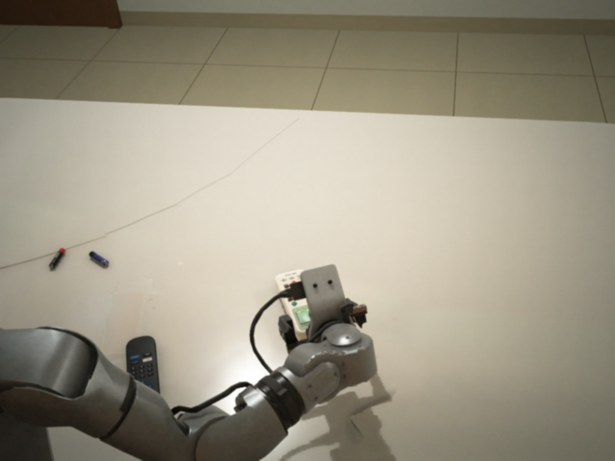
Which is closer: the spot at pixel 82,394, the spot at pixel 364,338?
the spot at pixel 82,394
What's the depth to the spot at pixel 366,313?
around 37.0 inches
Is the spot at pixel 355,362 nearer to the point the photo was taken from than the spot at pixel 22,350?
no
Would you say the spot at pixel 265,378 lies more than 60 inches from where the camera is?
no
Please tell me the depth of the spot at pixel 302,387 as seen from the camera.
around 30.4 inches
